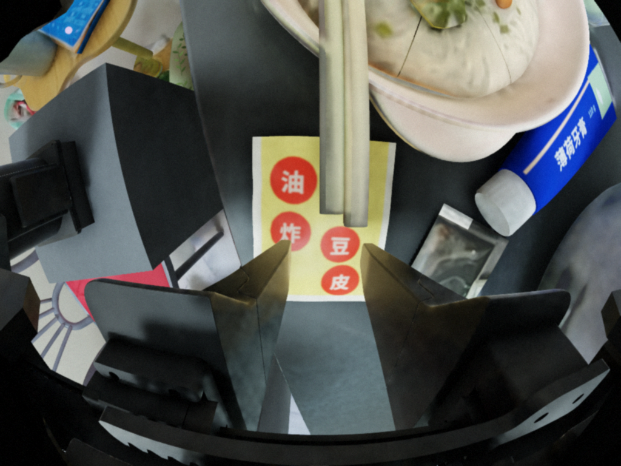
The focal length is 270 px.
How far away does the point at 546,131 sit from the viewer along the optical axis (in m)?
0.101

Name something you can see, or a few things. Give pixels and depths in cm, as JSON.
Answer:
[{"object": "wooden chopstick", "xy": [335, 201], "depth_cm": 7.5}, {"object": "pink bowl", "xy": [459, 121], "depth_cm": 7.3}, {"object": "chair", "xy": [56, 313], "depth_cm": 48.3}]

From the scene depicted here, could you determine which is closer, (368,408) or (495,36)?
(495,36)

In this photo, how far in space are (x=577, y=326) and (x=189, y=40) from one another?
10.09 inches

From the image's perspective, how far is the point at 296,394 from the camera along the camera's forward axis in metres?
0.190

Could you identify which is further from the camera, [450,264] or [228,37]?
[450,264]

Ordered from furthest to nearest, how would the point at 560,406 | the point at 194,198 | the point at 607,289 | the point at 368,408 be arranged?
the point at 194,198 > the point at 368,408 > the point at 607,289 > the point at 560,406

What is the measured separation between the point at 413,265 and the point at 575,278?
10.4 cm

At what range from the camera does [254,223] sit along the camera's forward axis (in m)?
0.138

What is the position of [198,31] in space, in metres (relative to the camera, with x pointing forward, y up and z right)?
(0.108, 0.107, -0.059)

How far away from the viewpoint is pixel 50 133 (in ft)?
0.402

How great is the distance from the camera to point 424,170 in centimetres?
13.3

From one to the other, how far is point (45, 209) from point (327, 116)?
155 mm

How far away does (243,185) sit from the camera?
137 mm

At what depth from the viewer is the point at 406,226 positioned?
0.143m

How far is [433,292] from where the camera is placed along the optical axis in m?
0.066

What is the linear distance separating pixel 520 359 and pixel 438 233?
11.2 cm

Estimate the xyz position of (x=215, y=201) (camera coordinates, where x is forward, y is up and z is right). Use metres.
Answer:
(0.286, 0.035, -0.105)
